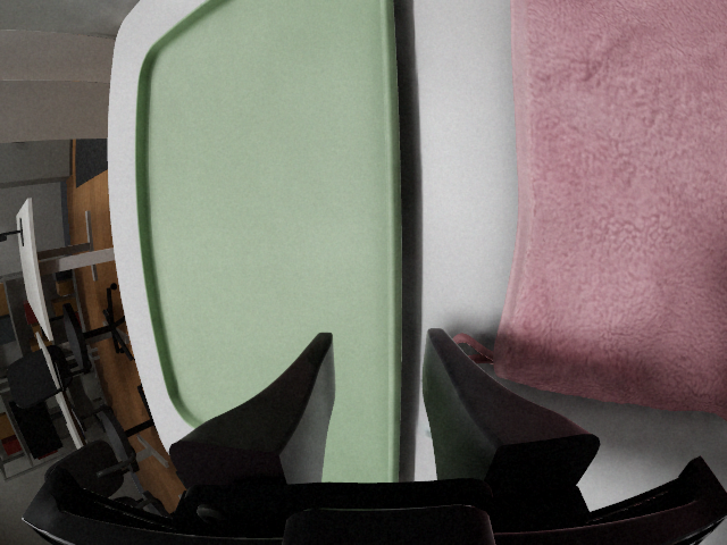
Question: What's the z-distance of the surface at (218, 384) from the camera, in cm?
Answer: 26.9 cm

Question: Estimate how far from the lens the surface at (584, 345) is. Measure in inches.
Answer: 4.5 in

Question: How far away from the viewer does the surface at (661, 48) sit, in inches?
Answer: 3.0 in

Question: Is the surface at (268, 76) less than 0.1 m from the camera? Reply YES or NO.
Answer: NO

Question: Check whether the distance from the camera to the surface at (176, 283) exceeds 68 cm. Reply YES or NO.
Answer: NO

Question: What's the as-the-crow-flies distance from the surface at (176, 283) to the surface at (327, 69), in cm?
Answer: 21.6 cm

